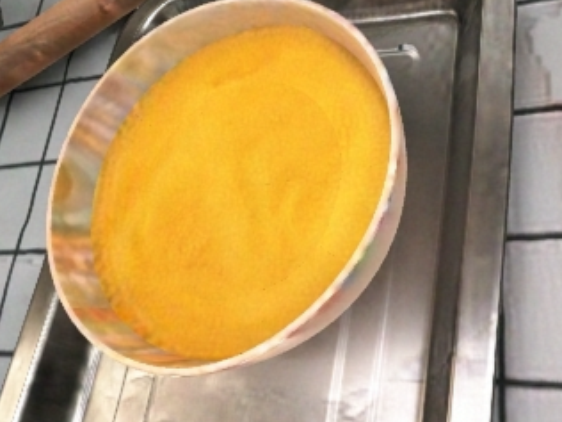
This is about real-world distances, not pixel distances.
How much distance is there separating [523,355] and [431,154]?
79 millimetres

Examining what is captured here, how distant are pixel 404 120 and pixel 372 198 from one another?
2.52 inches

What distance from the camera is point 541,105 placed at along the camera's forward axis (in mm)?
160

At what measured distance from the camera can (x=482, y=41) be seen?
6.42 inches

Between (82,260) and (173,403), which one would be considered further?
(173,403)

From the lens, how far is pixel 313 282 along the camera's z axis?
13.6cm

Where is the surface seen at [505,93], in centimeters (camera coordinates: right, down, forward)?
(7.6, -4.0, 15.2)

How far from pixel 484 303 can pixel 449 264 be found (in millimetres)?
21

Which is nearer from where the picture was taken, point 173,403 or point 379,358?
point 379,358

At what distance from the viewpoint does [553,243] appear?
0.144 m

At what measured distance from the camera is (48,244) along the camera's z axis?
0.168 metres

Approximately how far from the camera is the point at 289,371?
6.88 inches

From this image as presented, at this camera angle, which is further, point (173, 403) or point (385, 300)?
point (173, 403)

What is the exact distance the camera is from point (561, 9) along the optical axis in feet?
0.551

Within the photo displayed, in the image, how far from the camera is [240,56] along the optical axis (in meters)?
0.174

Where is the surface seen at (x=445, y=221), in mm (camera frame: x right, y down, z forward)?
(59, 4, 163)

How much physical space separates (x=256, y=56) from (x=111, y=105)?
2.13 inches
